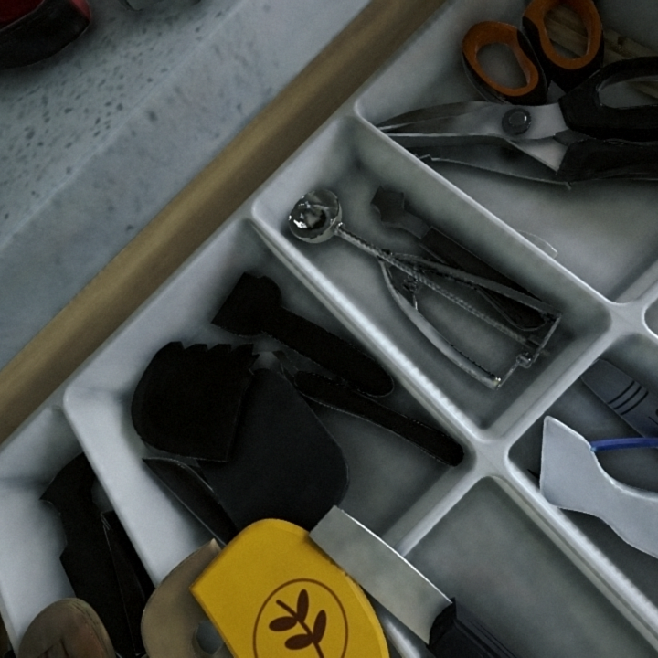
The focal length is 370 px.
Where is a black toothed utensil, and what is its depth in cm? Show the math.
Position in the image: (214, 382)
Opposite edges: (173, 454), (206, 344)
Span in pixels = sqrt((206 - 173)^2 + (454 - 344)^2) = 115 px
Real span: about 8.0 cm
Distance from the camera = focal length * real span / span in pixels = 370 * 8.0 / 115 = 25.7 cm
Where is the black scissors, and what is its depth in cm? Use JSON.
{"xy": [599, 138], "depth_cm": 23.2}
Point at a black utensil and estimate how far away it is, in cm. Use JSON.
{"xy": [249, 296], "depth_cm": 28.2}
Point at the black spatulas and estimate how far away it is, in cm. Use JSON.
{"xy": [309, 475], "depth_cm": 20.9}
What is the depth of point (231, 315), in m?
0.281
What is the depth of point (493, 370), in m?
0.236
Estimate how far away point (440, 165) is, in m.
0.279
